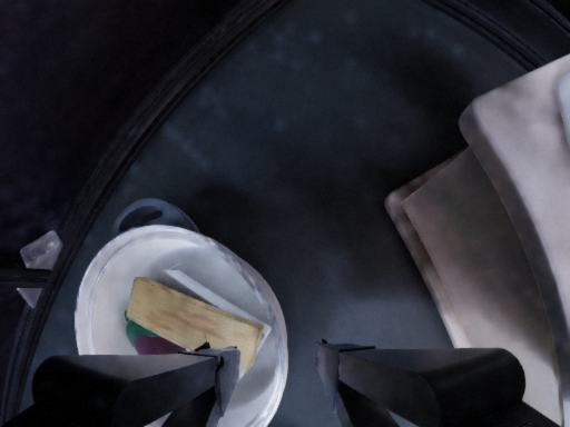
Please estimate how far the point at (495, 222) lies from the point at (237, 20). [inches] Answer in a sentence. The distance from the point at (495, 222) to the point at (237, 20) is 9in.
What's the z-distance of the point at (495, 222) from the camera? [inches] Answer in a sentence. The z-distance from the camera to the point at (495, 222) is 3in.
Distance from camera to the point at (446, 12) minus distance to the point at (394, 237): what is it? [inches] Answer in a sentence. The depth gap between the point at (394, 237) and the farther point at (446, 12) is 1in.
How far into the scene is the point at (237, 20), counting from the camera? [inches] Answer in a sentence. Seen from the camera, the point at (237, 20) lies at a depth of 7in.
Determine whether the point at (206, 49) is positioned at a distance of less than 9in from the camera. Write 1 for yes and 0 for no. 1
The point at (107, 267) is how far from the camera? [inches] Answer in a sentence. The depth of the point at (107, 267) is 5in.
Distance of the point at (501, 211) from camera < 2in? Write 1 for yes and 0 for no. 0
